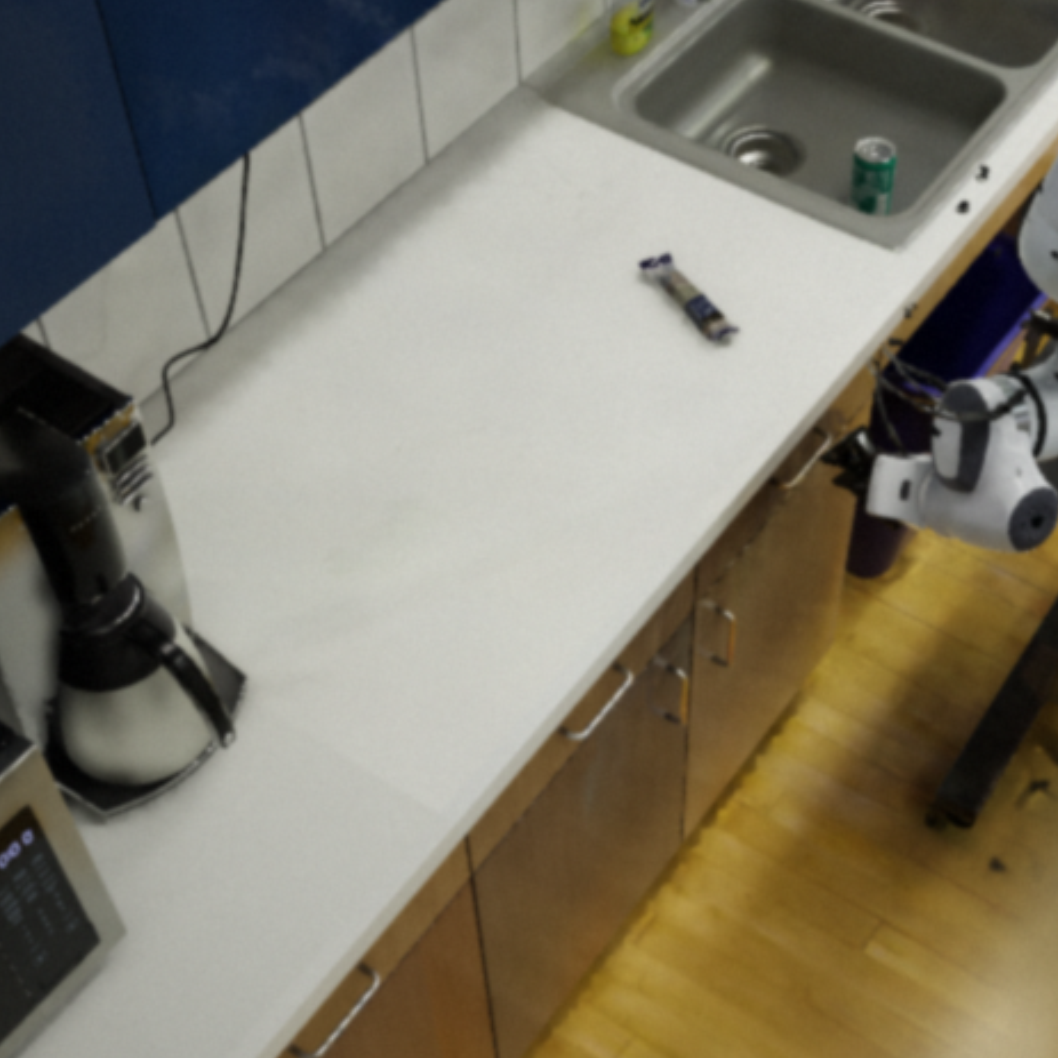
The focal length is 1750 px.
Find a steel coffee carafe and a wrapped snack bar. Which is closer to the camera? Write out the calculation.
Steel coffee carafe: pixel (113, 702), depth ≈ 157.4 cm
Wrapped snack bar: pixel (716, 325), depth ≈ 205.0 cm
Depths: 157.4 < 205.0
Closer to the camera: steel coffee carafe
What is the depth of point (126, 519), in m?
1.548
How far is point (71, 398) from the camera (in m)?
1.483
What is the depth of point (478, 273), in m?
2.122
